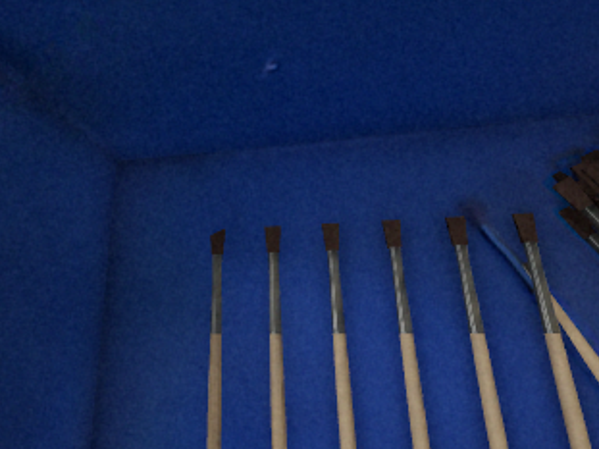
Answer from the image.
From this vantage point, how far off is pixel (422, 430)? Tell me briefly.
It's roughly 158mm from the lens.
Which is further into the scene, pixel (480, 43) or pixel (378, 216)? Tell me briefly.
Pixel (378, 216) is more distant.
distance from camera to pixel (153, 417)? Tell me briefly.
It's 166mm away.
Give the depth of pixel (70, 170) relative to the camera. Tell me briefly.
153mm from the camera.
